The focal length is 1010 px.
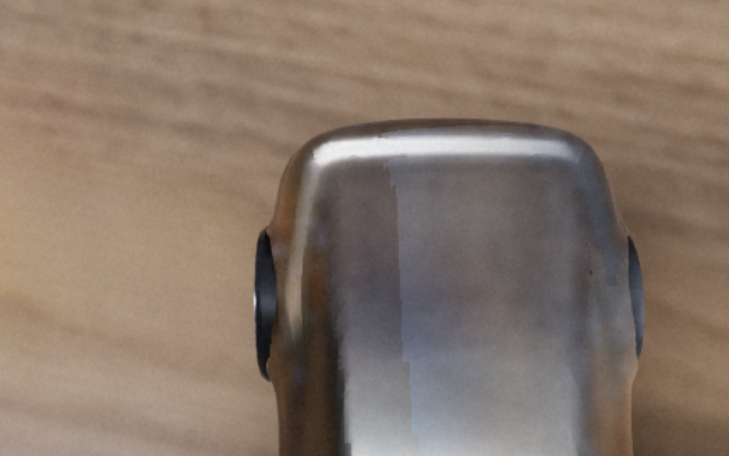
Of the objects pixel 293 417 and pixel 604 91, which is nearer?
pixel 293 417

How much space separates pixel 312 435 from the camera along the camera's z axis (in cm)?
9.6

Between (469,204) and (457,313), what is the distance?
0.01 m

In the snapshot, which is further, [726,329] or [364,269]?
[726,329]

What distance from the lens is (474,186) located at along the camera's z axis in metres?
0.10

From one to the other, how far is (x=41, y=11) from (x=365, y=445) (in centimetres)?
11.3

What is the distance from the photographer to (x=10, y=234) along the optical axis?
163 millimetres

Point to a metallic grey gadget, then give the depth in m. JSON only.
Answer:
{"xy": [519, 261], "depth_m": 0.098}

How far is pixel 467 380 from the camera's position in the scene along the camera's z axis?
0.304 feet

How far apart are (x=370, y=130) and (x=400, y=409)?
0.03 meters

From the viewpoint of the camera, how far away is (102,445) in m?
0.15

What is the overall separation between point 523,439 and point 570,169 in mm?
29

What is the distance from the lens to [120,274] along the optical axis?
0.16 m

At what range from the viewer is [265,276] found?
0.10m

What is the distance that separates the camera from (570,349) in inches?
3.72

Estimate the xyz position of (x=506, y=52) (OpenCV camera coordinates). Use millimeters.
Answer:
(24, -30, 171)

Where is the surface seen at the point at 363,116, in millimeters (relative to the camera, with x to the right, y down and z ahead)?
(0, -19, 168)
